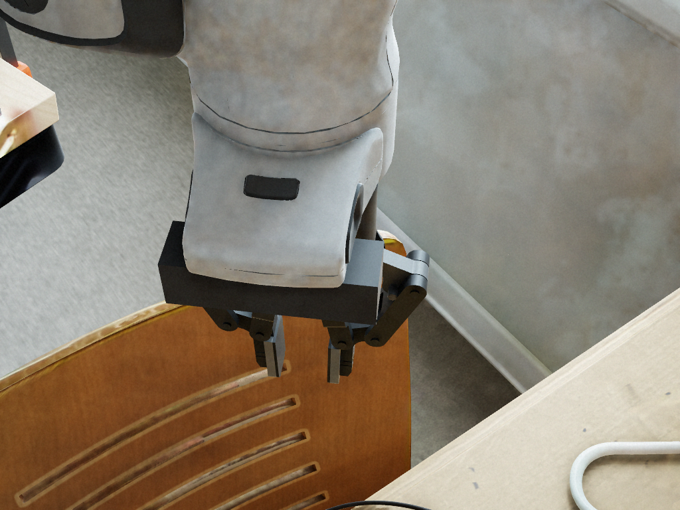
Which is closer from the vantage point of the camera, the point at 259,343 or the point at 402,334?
the point at 259,343

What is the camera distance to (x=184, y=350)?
649 millimetres

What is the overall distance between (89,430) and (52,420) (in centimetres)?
3.1

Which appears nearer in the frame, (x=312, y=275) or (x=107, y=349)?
(x=312, y=275)

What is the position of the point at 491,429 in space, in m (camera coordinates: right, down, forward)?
(0.100, 0.115, 0.622)

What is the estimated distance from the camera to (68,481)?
653 mm

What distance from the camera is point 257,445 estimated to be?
28.62 inches

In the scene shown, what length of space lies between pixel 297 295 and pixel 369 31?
110mm

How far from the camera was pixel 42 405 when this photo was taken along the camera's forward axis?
0.611 metres

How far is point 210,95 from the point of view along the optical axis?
371 mm

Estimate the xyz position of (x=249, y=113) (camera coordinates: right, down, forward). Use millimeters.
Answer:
(-35, -55, 363)

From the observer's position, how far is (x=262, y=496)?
0.758 metres

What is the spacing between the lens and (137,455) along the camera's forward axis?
0.678m

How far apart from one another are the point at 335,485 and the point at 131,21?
20.91 inches

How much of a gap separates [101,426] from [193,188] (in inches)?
13.02

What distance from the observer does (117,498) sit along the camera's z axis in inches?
26.98

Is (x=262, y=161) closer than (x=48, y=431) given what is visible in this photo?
Yes
